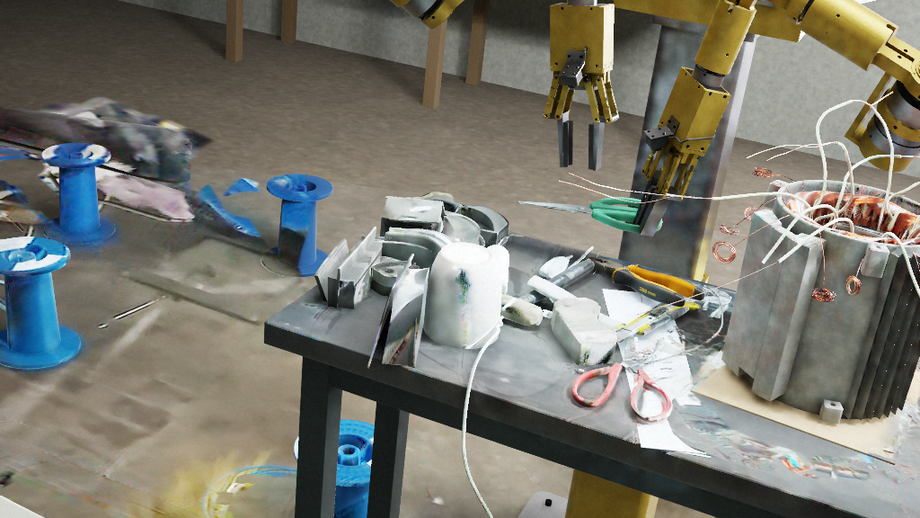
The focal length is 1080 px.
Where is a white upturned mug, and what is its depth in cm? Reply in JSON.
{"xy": [463, 290], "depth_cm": 133.1}
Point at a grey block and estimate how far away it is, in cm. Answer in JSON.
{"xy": [576, 324], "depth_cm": 138.2}
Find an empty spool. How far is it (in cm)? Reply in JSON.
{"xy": [299, 200], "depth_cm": 341.9}
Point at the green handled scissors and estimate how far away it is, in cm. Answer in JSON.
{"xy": [606, 214], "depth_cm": 160.0}
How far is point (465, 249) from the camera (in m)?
1.37
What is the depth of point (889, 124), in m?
1.39
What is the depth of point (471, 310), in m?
1.34
